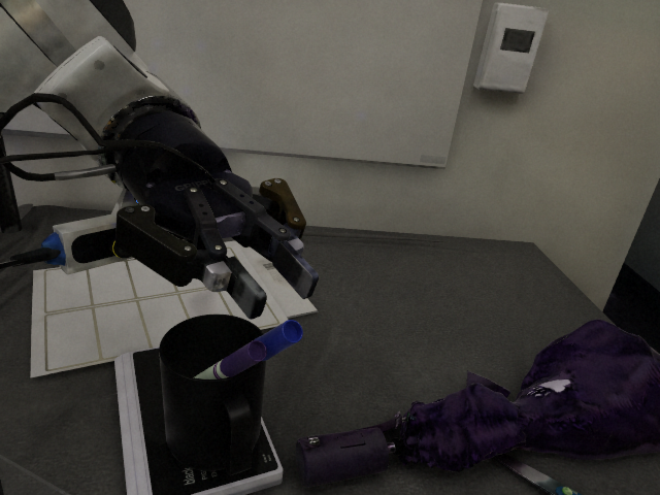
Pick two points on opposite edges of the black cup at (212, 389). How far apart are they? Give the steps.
True size: about 12.4 cm
Edges: (212, 314), (212, 471)
Size in the image = 471 - 314 = 157 px
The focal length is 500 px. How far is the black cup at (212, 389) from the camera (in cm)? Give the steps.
Depth = focal length * true size / size in the image = 500 * 12.4 / 157 = 39.5 cm
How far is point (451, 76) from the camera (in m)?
0.789
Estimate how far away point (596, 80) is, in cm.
80.9
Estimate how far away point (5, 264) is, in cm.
35.2
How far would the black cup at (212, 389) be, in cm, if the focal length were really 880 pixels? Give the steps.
Depth = focal length * true size / size in the image = 880 * 12.4 / 157 = 69.5 cm
